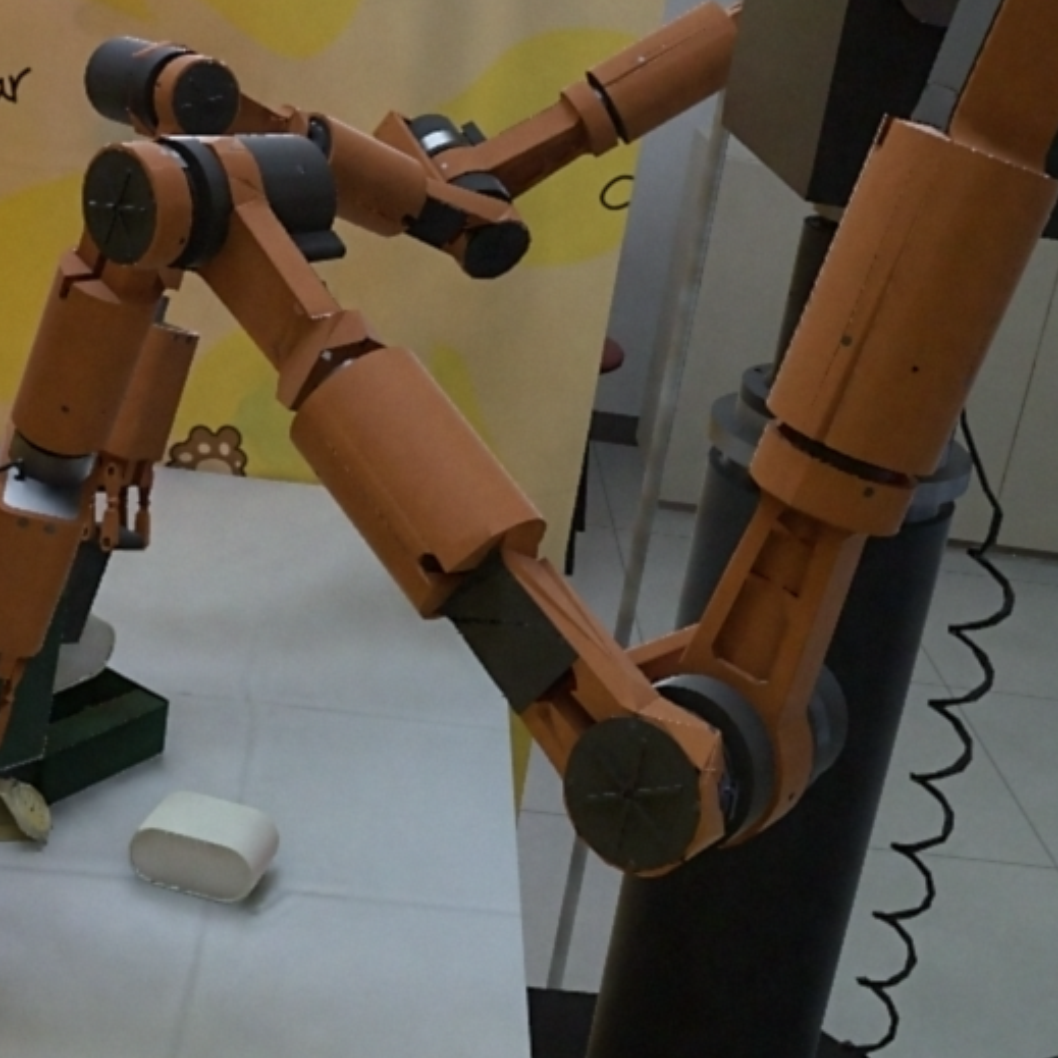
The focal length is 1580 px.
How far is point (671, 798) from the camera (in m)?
0.550
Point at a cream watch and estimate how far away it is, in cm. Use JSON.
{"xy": [29, 818], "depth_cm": 90.7}
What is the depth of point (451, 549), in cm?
57.6
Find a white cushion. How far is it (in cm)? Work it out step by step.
Location: (178, 849)
Endpoints: (138, 829), (268, 864)
Apparent size = sqrt((268 - 138)^2 + (864 - 829)^2) = 135 px
Physical size: about 7.5 cm
Distance from the camera = focal length * physical size / apparent size = 1580 * 7.5 / 135 = 87.8 cm
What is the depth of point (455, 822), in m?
1.012
